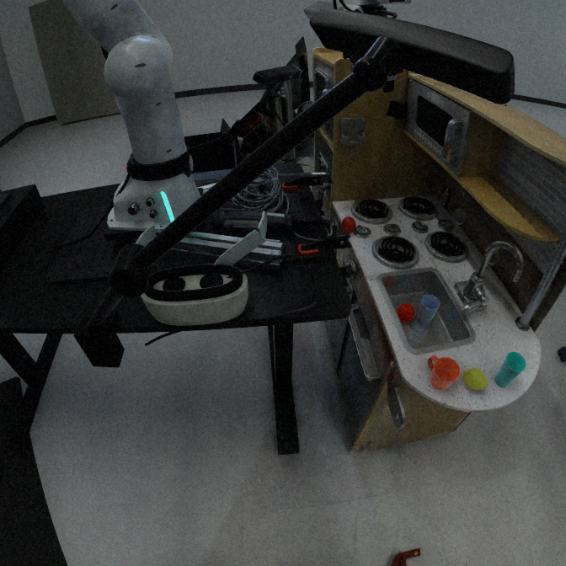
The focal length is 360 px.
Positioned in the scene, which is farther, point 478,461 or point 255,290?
point 478,461

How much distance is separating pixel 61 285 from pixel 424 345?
2.766 feet

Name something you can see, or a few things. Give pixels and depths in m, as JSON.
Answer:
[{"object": "microwave door", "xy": [425, 109], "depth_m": 0.859}, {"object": "headset", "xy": [226, 301], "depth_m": 0.566}, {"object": "grey cable", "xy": [268, 175], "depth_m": 0.875}, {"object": "orange cup", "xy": [445, 368], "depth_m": 0.674}]

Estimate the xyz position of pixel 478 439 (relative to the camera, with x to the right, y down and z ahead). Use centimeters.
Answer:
(72.5, 56.9, 110.2)

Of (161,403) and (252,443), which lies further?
(161,403)

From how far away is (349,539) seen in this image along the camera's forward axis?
2.933 feet

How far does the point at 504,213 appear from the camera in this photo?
0.661m

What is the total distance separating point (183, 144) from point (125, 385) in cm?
101.1

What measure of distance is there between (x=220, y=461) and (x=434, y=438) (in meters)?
0.737

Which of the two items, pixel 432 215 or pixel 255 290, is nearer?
pixel 255 290

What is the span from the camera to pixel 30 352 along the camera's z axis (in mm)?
1342

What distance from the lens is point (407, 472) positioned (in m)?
1.043

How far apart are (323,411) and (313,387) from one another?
0.104 m

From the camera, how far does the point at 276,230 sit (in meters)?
0.780

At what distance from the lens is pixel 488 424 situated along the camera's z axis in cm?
113.9

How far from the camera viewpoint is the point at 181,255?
72.0 centimetres

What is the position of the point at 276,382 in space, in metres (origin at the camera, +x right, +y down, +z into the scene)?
(-0.016, 0.355, 1.252)

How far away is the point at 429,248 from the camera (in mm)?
955
